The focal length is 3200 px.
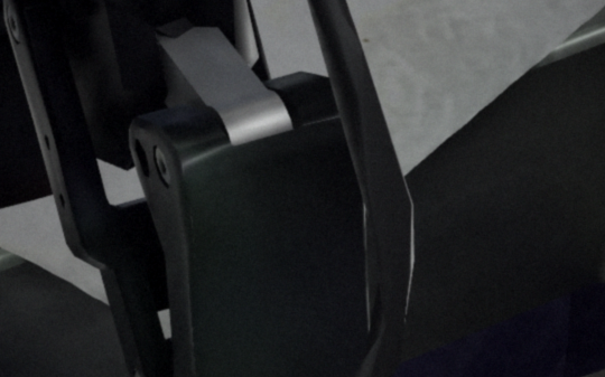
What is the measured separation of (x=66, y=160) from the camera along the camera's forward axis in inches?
18.55

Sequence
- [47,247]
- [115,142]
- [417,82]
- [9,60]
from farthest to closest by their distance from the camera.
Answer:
[417,82] → [47,247] → [9,60] → [115,142]

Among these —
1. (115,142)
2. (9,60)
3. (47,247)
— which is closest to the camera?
(115,142)

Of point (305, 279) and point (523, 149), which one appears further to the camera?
point (523, 149)

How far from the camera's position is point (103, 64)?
18.18 inches

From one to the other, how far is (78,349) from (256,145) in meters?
0.261

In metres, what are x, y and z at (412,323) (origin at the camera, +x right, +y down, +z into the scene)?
(0.026, 0.031, 0.741)

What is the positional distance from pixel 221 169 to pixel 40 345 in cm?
25.6

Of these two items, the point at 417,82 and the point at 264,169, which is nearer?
the point at 264,169

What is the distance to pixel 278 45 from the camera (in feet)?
2.330

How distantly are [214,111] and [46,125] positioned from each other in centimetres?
4.5

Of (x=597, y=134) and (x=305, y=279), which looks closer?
(x=305, y=279)

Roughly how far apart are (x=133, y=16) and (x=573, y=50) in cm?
27.7

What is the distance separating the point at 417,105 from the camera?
2.276 ft

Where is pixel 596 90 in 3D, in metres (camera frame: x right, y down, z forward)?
(0.067, -0.022, 0.729)

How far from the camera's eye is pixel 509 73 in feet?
2.306

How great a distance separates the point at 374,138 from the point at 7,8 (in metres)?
0.113

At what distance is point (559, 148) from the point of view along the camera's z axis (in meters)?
0.733

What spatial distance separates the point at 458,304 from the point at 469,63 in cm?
6.8

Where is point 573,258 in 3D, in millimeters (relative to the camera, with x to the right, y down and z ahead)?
(64, 17, 759)

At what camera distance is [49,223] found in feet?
2.177

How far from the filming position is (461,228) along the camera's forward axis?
28.77 inches

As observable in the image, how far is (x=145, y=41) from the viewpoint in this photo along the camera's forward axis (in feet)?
1.484
